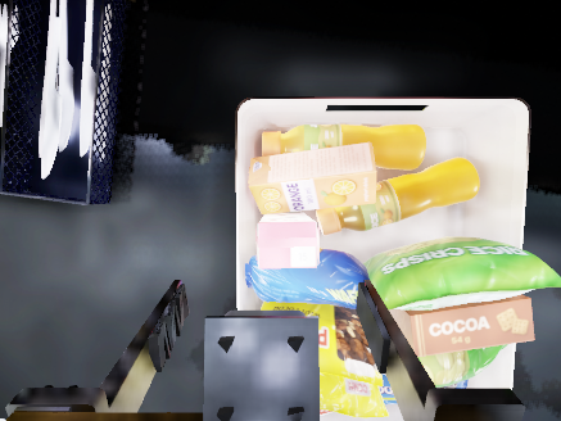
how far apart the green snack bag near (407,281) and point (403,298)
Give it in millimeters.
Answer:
14
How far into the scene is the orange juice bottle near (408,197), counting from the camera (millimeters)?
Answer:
325
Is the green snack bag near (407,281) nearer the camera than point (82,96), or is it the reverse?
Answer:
green snack bag near (407,281)
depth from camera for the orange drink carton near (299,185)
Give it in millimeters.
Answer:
304
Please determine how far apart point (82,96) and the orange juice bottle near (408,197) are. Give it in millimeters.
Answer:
368
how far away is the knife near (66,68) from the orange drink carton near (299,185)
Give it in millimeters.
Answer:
293
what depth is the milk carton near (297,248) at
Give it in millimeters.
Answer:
251
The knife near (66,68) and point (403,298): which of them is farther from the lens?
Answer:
knife near (66,68)
